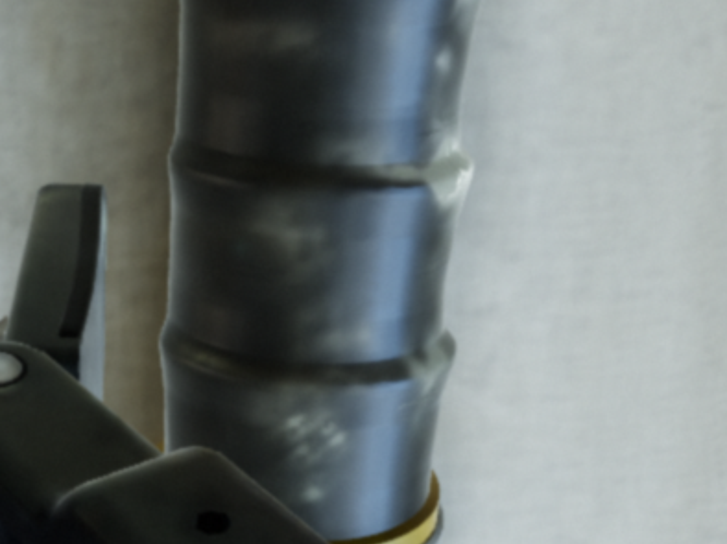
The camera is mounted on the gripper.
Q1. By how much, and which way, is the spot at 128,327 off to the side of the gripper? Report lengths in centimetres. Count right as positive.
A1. -3.6

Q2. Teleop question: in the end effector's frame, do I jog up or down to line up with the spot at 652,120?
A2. down

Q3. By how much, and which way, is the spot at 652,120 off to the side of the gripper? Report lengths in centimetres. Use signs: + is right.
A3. 5.0

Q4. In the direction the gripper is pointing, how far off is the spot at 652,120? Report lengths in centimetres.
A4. 8.3

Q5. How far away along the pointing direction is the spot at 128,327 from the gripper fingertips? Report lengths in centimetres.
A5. 7.6

